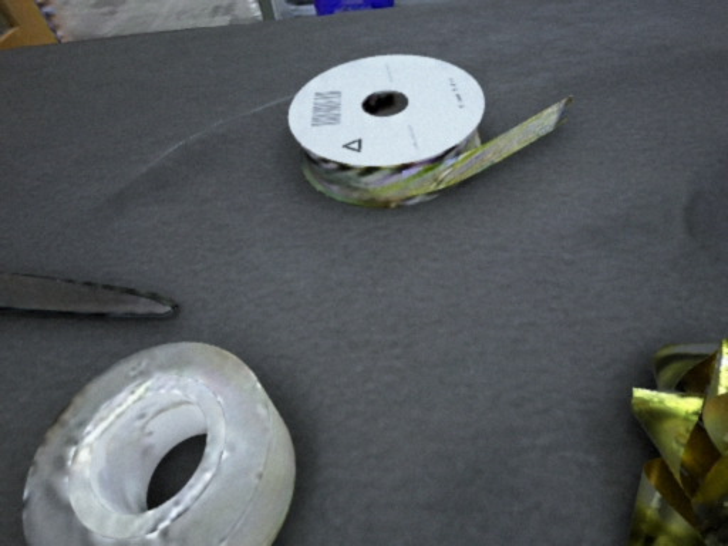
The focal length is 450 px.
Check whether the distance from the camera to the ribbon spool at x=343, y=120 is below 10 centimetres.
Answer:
no
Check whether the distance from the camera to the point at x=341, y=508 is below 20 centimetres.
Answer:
yes
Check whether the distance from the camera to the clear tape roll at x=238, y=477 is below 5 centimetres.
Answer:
no
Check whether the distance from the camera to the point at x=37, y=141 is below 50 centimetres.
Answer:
yes
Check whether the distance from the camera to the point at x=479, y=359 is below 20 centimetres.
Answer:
yes
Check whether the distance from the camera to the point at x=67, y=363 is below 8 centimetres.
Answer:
no
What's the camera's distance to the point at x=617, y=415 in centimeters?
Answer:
12.1 centimetres
